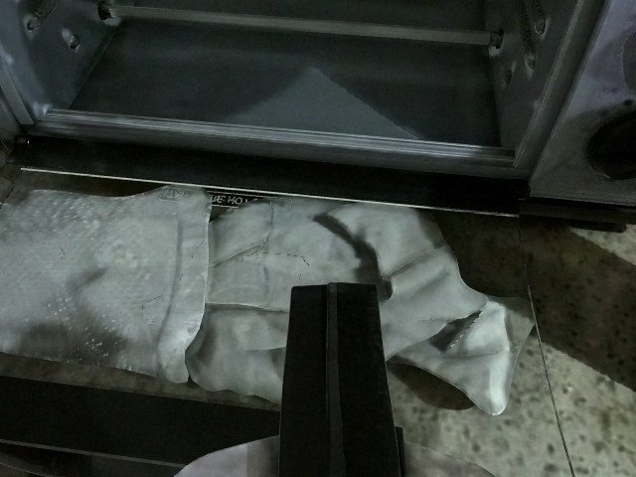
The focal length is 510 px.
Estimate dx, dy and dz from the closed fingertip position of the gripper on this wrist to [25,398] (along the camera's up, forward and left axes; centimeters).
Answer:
(-4.5, 11.1, 11.1)

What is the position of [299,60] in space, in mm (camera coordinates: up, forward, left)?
(125, 359, 13)

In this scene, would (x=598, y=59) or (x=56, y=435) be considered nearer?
(x=56, y=435)

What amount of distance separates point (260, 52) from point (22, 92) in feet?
0.512

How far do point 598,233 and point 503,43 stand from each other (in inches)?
5.25

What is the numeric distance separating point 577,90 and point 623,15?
0.112 feet

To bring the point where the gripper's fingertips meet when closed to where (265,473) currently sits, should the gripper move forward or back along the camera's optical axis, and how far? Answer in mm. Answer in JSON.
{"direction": "back", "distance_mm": 28}

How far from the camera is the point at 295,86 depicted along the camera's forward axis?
0.341 m

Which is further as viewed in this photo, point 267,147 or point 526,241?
point 526,241

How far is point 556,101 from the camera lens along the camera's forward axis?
0.244 meters

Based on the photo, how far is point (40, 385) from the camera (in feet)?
0.645

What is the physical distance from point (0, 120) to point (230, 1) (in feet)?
0.655

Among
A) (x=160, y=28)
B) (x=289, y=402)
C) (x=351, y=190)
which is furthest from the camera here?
(x=160, y=28)

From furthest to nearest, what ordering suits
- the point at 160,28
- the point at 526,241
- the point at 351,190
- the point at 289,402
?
the point at 160,28 > the point at 526,241 > the point at 351,190 > the point at 289,402

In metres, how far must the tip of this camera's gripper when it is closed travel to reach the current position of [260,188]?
0.208

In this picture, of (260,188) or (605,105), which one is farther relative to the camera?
(260,188)

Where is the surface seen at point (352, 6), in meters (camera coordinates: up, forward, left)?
(0.181, 0.401, -0.027)

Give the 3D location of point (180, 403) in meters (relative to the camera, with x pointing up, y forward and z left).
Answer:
(-0.062, 0.193, 0.052)

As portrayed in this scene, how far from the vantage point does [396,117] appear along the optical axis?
32.3 cm

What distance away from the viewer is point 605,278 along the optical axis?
29.3 cm

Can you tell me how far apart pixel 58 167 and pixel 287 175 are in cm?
13.0

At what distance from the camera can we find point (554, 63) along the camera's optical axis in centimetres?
23.2

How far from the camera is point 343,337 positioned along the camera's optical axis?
0.063 meters

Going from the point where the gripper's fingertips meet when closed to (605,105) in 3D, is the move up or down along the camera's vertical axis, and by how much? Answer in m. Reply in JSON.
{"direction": "up", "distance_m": 0.076}

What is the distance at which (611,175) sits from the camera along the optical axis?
0.792ft

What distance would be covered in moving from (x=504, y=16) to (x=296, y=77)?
5.53 inches

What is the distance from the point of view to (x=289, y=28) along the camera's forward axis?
34.4 centimetres
